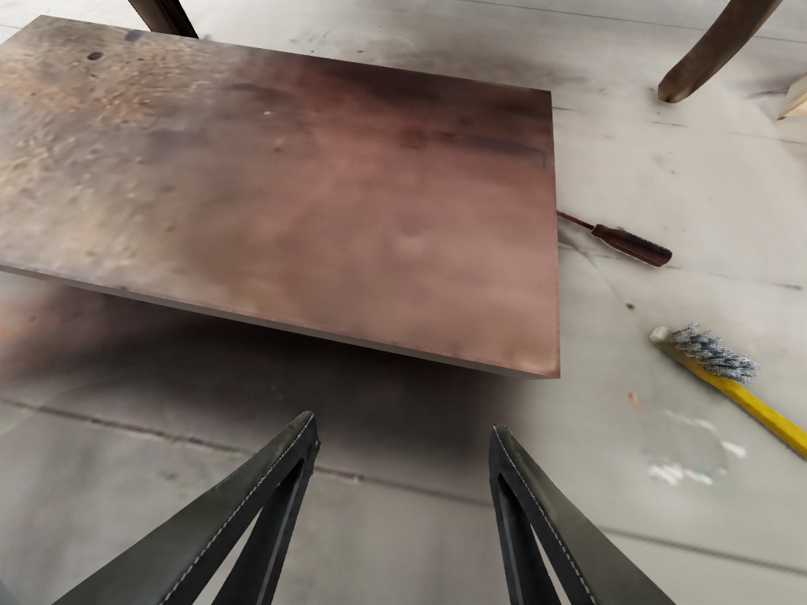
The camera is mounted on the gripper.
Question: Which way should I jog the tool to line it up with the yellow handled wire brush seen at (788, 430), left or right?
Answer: Measured against the claw, the yellow handled wire brush seen at (788, 430) lies right.

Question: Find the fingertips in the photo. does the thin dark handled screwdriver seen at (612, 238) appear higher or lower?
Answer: In the photo, the thin dark handled screwdriver seen at (612, 238) appears higher than the fingertips.

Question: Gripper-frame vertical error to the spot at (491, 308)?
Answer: The TCP, moving up or down in the gripper's frame to center on the spot at (491, 308), needs to go 40 millimetres up.

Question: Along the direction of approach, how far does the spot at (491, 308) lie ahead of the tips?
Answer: The fingertips would draw level with the spot at (491, 308) after a forward move of 22 millimetres.

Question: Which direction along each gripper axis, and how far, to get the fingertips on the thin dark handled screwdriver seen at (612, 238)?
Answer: Relative to the gripper's fingertips, the thin dark handled screwdriver seen at (612, 238) is positioned 151 millimetres right, 40 millimetres up and 144 millimetres forward.

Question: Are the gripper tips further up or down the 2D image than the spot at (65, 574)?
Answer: In the 2D image, the gripper tips appear further up.

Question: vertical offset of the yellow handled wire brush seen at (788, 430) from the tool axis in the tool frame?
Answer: The up/down offset of the yellow handled wire brush seen at (788, 430) from the tool axis, in the gripper's own frame, is 51 millimetres down.

